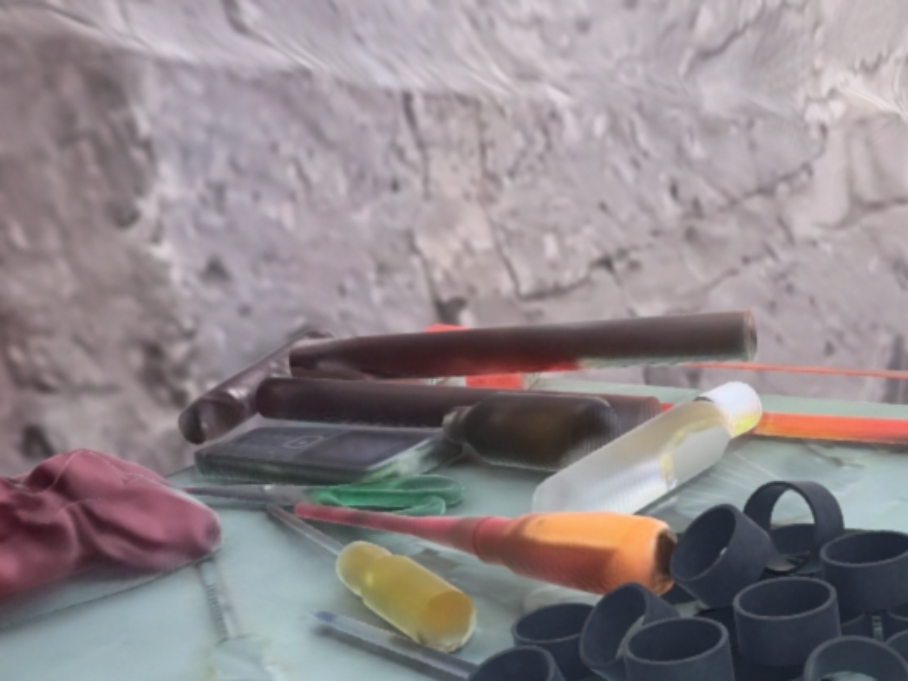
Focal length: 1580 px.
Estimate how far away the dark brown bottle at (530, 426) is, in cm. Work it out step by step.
Actual size ≈ 3.2 cm
Edge pixels: (529, 467), (532, 393)
Apparent size = √((532 − 529)² + (467 − 393)²) = 74 px
Distance = focal length × actual size ÷ apparent size = 1580 × 3.2 ÷ 74 = 68.3 cm
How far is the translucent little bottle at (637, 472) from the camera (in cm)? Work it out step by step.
Actual size ≈ 2.8 cm
Edge pixels: (618, 439), (653, 500)
Apparent size = √((653 − 618)² + (500 − 439)²) = 70 px
Distance = focal length × actual size ÷ apparent size = 1580 × 2.8 ÷ 70 = 63.2 cm
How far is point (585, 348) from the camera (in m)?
0.74
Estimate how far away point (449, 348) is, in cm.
76.7
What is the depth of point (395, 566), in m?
0.55
